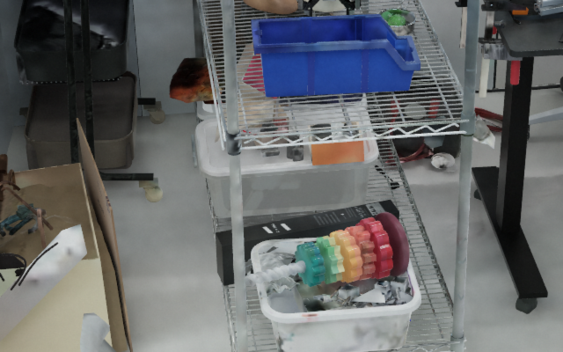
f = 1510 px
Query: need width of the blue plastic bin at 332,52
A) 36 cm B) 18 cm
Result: B
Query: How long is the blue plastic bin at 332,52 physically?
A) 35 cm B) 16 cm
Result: A
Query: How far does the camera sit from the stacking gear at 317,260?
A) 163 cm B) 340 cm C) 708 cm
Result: B
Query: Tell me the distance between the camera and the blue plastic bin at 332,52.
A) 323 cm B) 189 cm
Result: A
